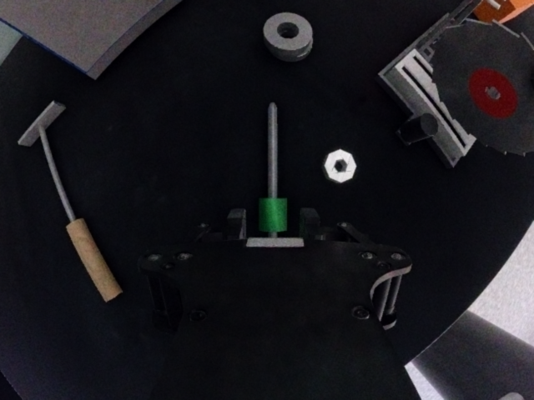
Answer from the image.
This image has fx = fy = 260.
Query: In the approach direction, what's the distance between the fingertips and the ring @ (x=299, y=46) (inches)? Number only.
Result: 1.7
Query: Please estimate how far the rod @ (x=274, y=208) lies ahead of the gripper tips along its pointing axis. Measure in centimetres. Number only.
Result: 2.5
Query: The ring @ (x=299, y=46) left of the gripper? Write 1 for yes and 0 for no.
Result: 0
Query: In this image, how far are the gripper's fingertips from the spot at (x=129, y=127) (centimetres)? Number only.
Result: 14.4
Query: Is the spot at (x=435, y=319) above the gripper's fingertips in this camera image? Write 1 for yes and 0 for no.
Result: 0
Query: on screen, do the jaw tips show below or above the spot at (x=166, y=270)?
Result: above
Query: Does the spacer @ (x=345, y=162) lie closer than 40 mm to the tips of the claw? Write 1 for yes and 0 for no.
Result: 0
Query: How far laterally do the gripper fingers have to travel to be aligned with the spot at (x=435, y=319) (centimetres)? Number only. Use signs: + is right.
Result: 15.8
